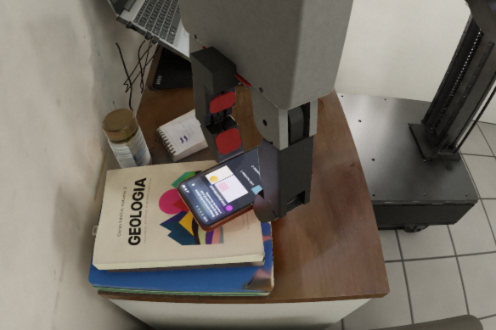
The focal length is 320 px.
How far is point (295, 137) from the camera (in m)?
0.255
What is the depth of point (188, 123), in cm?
59.4
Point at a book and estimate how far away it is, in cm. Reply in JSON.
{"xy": [240, 294], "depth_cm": 42.7}
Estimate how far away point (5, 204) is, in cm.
32.2
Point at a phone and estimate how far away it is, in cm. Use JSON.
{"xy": [229, 192], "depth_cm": 39.0}
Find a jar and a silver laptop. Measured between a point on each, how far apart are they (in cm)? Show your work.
Jar: at (131, 150), depth ≈ 49.2 cm
Silver laptop: at (156, 2), depth ≈ 67.7 cm
Difference across the image ≈ 43.4 cm
Depth difference = 67.7 - 49.2 = 18.5 cm
Distance = √(difference across the image² + depth difference²) = √(43.4² + 18.5²) = 47.2 cm
